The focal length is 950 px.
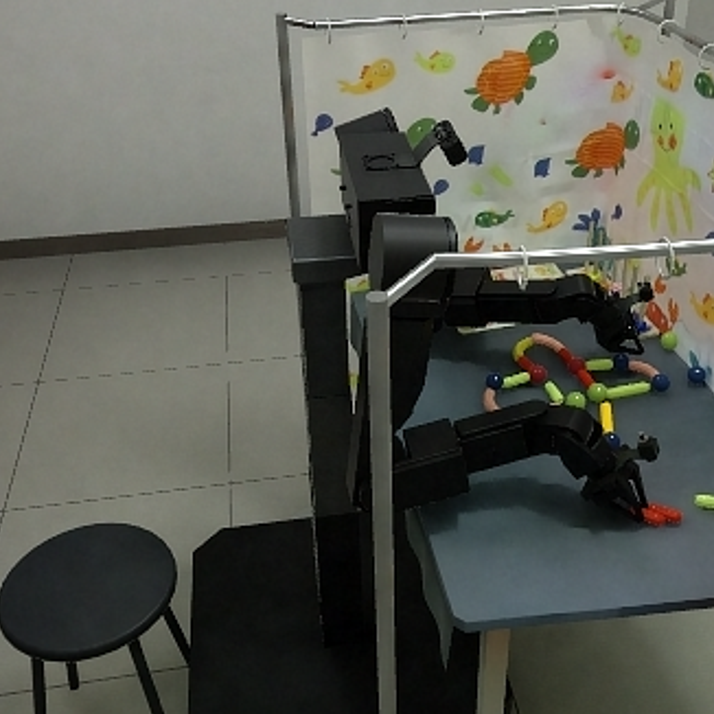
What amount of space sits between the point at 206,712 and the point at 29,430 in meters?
1.399

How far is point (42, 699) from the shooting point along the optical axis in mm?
1839

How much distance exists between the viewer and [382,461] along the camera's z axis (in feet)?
3.334

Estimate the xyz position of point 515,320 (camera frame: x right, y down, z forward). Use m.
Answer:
(0.301, -0.069, 1.782)

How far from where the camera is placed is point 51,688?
2.191m

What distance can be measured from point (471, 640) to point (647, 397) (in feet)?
2.000

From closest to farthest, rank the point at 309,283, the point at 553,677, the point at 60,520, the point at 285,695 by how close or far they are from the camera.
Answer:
the point at 309,283 → the point at 285,695 → the point at 553,677 → the point at 60,520

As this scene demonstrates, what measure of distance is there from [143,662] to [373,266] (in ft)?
3.064

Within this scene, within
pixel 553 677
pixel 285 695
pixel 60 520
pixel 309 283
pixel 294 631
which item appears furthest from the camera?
pixel 60 520

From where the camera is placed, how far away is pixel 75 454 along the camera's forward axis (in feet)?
9.365

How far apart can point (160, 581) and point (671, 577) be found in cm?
93.0

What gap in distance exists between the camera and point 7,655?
227.1 centimetres

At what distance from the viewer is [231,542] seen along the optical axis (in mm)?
2191

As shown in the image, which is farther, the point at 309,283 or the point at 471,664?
the point at 471,664

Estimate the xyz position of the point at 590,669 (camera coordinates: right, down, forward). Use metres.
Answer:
(0.528, 0.704, 2.151)

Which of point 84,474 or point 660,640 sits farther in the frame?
point 84,474

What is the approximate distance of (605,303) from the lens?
5.664ft

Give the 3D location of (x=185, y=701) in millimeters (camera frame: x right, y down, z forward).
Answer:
(-369, 747, 2143)

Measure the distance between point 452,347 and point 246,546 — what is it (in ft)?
2.211

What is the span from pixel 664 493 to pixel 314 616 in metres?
0.812

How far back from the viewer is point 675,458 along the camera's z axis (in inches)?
63.40

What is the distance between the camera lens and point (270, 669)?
190.4cm

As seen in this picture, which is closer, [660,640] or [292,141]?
[292,141]
